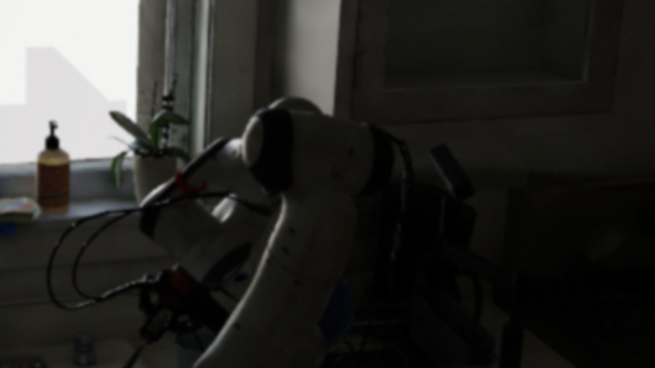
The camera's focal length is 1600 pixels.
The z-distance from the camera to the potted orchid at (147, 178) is 3.10 metres.
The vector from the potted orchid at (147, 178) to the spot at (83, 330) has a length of 0.33 metres.
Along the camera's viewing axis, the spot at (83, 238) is 3.09 metres out.
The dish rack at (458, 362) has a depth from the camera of 2.89 metres.
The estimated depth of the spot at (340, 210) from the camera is 2.16 metres.
